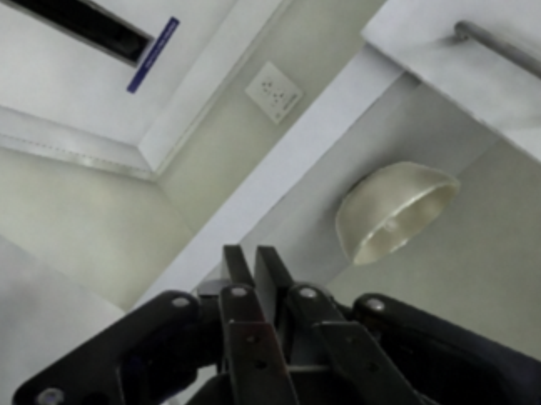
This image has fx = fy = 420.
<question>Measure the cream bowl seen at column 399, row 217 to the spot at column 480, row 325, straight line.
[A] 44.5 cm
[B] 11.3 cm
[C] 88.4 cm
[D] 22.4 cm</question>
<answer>D</answer>
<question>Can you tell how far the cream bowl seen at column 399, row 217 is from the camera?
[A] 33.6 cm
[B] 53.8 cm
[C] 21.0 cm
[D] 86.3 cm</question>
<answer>B</answer>
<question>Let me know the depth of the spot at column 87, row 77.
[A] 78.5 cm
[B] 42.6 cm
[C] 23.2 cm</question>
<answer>A</answer>
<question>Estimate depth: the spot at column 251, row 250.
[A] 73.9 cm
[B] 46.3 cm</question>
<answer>B</answer>
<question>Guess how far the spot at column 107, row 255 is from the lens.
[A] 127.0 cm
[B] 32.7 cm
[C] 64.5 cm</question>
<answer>C</answer>
